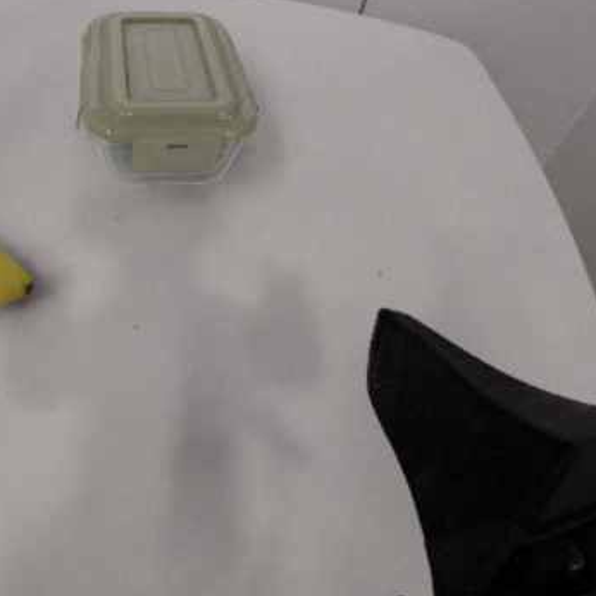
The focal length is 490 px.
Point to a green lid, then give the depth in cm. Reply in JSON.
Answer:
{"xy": [162, 100], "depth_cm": 24.3}

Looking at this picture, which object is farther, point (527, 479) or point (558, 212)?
point (558, 212)

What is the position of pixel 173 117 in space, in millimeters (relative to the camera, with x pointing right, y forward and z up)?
(-64, 243, 96)

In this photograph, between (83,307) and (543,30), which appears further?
(543,30)

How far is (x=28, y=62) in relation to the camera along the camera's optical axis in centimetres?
31.9

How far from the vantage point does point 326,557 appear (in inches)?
8.50

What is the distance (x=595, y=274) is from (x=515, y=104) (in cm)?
25.6

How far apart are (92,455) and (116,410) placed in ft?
0.082

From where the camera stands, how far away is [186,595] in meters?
0.189

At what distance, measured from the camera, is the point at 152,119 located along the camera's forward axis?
0.239m

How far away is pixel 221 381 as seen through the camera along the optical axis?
0.243 m

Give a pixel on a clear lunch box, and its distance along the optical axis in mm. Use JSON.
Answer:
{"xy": [117, 161], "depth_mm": 254}

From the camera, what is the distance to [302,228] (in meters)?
0.307

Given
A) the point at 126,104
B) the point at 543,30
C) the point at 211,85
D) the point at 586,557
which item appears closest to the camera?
the point at 586,557

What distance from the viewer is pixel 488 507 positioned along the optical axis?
0.079 m

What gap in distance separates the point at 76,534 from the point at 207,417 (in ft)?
0.275

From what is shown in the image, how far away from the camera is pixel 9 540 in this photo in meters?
0.173

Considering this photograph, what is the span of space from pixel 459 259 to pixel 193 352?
19.7cm

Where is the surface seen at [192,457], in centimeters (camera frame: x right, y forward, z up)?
(-4.7, 22.0, -7.6)
